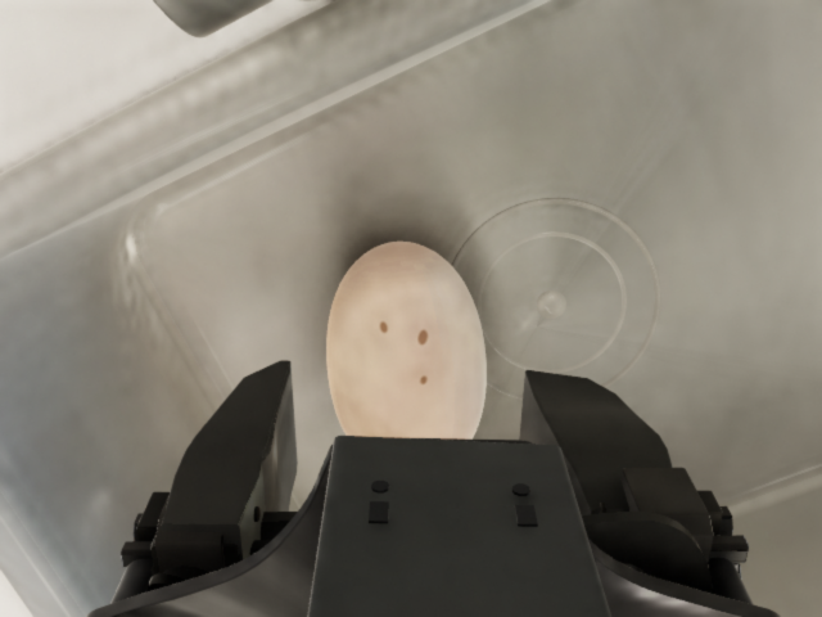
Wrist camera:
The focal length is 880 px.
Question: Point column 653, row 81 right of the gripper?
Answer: Yes.

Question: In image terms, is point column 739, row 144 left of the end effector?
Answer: No.

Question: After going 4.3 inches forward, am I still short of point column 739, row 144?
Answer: No.

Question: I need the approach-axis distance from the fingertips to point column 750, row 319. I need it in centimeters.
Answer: About 6 centimeters.

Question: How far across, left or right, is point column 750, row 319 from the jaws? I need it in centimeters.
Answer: 9 centimeters right.

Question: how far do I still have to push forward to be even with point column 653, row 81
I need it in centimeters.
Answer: About 6 centimeters.

